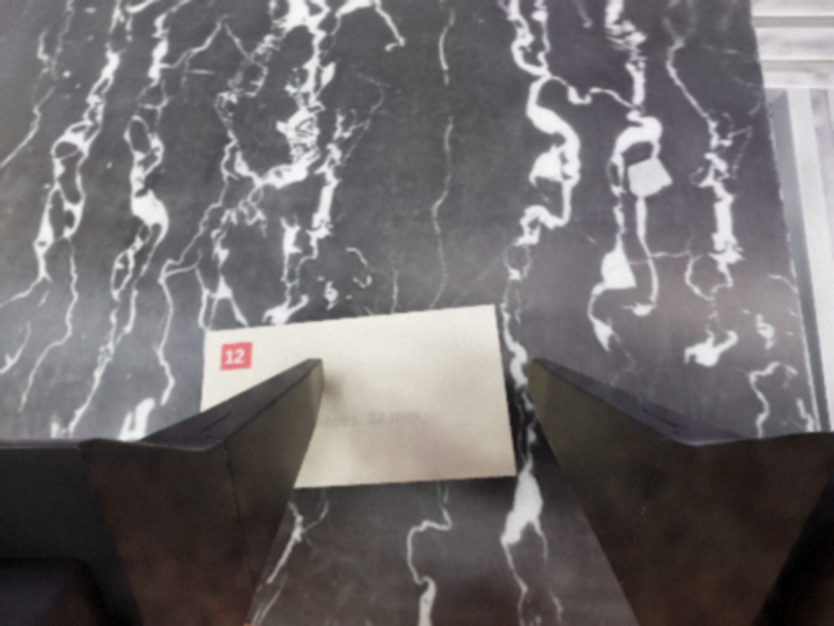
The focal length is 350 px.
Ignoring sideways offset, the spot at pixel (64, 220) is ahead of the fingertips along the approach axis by 11.3 cm.
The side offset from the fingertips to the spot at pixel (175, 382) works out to 11.8 cm to the left.
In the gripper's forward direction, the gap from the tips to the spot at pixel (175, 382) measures 5.3 cm.
